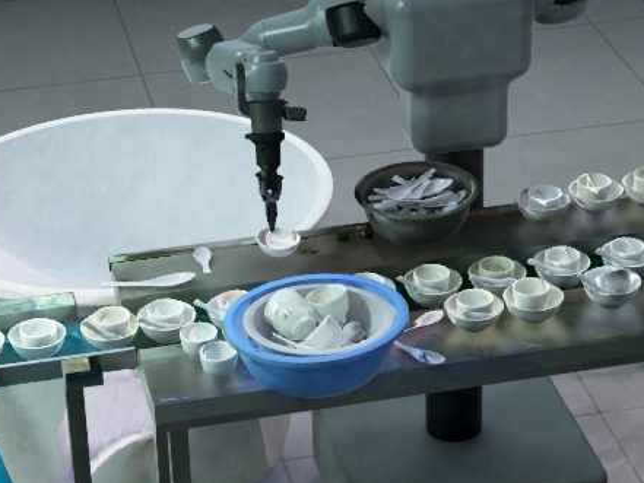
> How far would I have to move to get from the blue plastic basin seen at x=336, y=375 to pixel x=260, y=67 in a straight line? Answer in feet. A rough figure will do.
approx 2 ft
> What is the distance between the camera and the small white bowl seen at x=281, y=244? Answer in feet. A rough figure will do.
It's 15 ft away.
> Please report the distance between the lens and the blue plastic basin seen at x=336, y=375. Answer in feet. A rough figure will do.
13 ft.
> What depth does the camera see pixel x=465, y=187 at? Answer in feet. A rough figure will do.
The camera is 15 ft from pixel x=465, y=187.
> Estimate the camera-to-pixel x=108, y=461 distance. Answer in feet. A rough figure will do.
That's 17 ft.
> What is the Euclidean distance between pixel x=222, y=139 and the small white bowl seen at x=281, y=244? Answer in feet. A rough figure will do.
Roughly 4 ft.
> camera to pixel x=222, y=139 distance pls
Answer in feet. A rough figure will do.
Pixel x=222, y=139 sits about 18 ft away.
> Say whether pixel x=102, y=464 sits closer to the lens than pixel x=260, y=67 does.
No.
